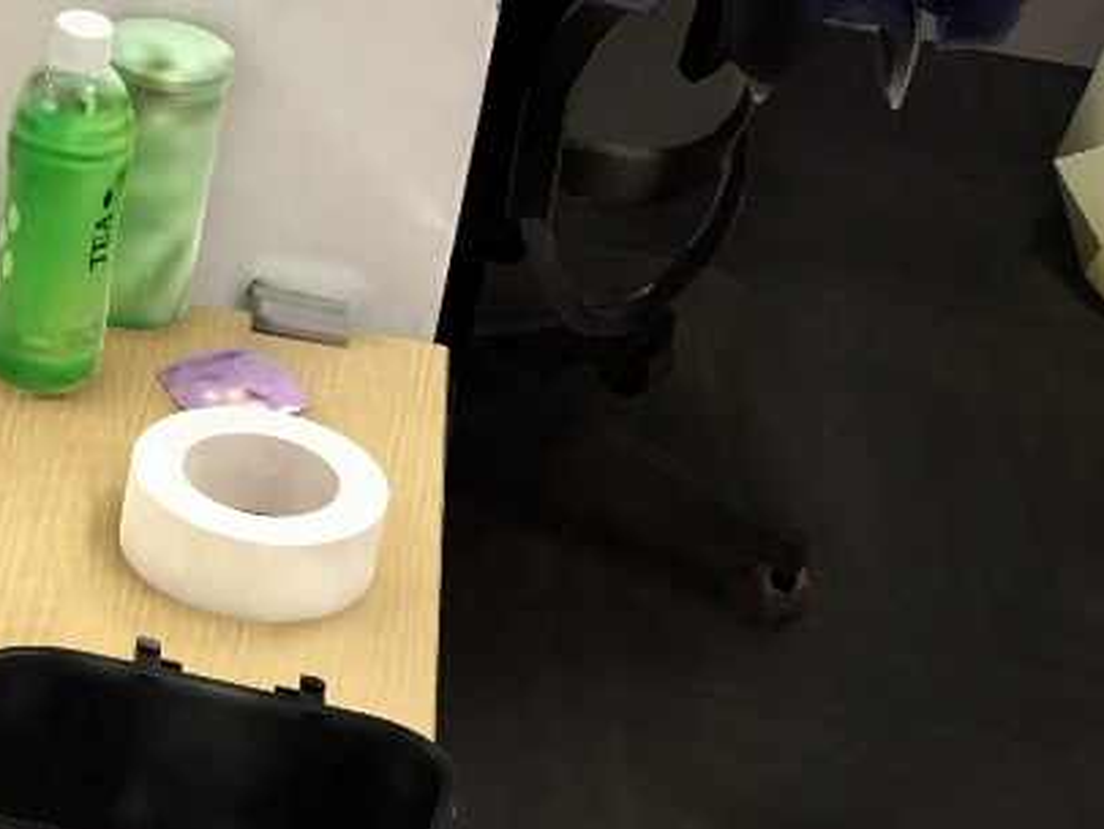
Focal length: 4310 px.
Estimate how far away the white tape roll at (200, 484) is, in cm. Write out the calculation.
Real size ~ 13.2 cm
Edge pixels: (125, 493), (381, 536)
Size in the image = sqrt((381 - 125)**2 + (536 - 493)**2) = 260 px
Depth = focal length * real size / size in the image = 4310 * 13.2 / 260 = 218.8 cm
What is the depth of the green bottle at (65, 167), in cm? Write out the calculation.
Real size ~ 21.1 cm
Edge pixels: (35, 392), (86, 11)
Size in the image = sqrt((86 - 35)**2 + (392 - 11)**2) = 384 px
Depth = focal length * real size / size in the image = 4310 * 21.1 / 384 = 236.8 cm
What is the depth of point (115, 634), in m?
2.143
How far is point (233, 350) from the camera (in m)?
2.395
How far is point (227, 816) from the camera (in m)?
1.622
